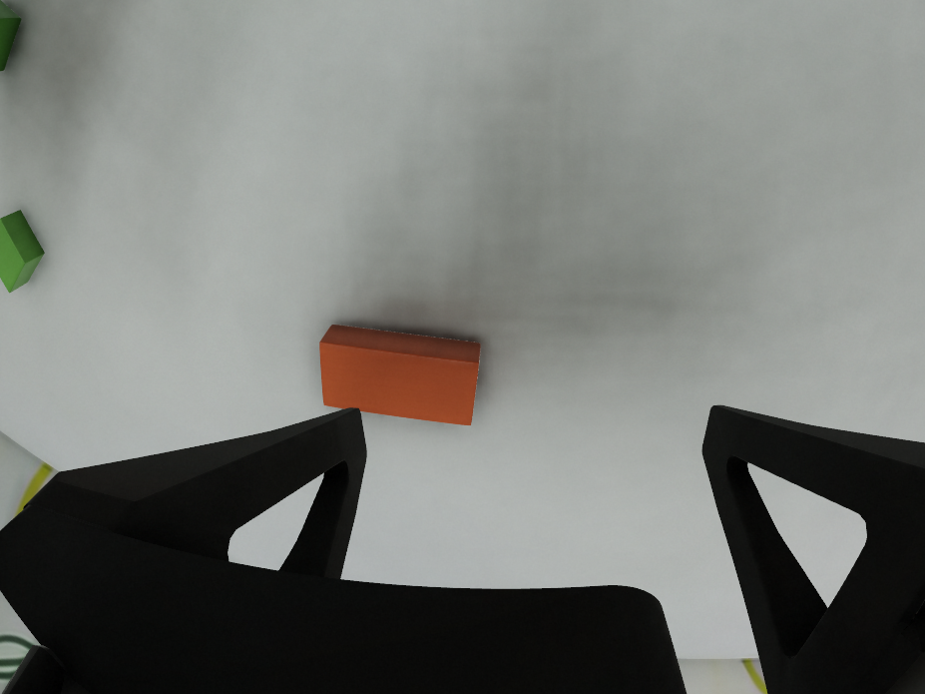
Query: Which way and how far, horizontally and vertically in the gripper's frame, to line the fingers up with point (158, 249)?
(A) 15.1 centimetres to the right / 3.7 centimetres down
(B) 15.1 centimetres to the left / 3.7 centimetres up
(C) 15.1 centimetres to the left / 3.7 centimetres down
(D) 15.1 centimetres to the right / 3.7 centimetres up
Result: (B) 15.1 centimetres to the left / 3.7 centimetres up
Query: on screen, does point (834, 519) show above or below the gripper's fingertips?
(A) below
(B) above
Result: (A) below
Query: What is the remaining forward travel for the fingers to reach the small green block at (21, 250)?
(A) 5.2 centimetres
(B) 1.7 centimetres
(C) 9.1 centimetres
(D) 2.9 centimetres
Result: (A) 5.2 centimetres
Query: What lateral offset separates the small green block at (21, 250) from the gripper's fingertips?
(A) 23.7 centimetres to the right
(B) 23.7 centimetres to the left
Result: (B) 23.7 centimetres to the left
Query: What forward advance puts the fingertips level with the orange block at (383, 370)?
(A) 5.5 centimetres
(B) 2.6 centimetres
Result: (A) 5.5 centimetres
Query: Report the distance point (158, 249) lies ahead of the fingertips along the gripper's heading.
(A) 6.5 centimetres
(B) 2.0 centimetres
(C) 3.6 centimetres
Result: (A) 6.5 centimetres
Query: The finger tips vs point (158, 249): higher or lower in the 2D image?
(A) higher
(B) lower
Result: (B) lower
